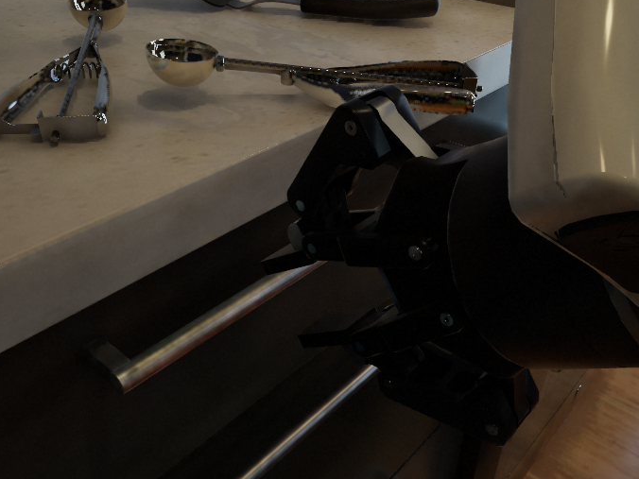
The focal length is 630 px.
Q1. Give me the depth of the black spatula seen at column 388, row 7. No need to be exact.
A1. It's about 53 centimeters away.

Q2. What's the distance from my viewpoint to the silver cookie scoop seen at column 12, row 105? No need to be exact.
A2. 37 centimeters from the camera.

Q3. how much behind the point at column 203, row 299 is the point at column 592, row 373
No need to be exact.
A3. The gap is 92 centimeters.

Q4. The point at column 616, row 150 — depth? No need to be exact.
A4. I'd say 9 centimeters.

